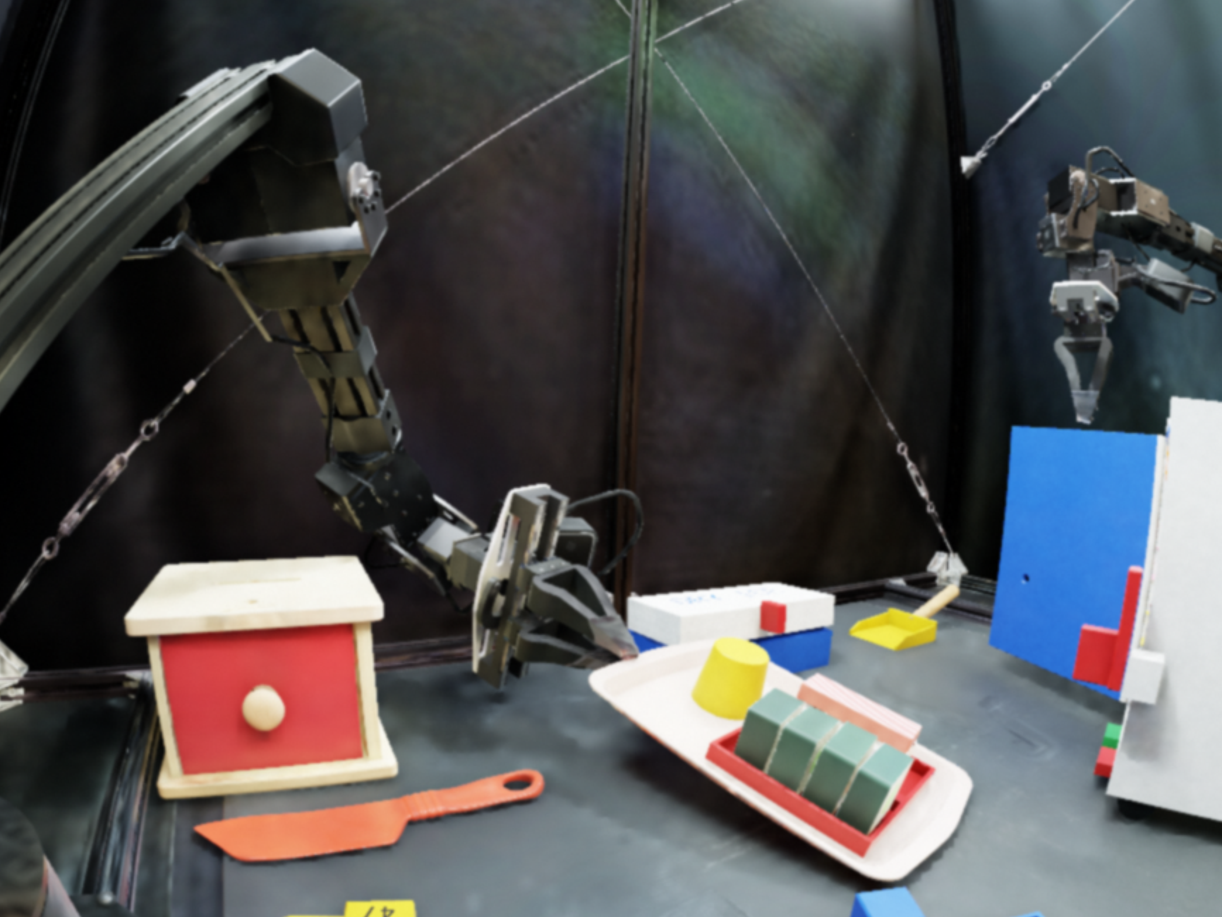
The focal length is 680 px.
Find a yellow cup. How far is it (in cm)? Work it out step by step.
Position in the image: (742, 660)
Opposite edges: (704, 665), (761, 692)
Apparent size = sqrt((761 - 704)**2 + (692 - 665)**2) = 63 px
Actual size ~ 4.0 cm
Distance from the camera = focal length * actual size / apparent size = 680 * 4.0 / 63 = 43.2 cm
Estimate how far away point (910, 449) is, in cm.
92.8
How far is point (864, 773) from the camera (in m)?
0.307
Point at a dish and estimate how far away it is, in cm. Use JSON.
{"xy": [772, 790], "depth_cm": 33.4}
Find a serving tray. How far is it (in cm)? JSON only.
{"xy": [641, 680], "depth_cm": 43.0}
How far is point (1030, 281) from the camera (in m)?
0.837
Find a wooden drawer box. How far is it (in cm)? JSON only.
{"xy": [301, 588], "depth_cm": 37.5}
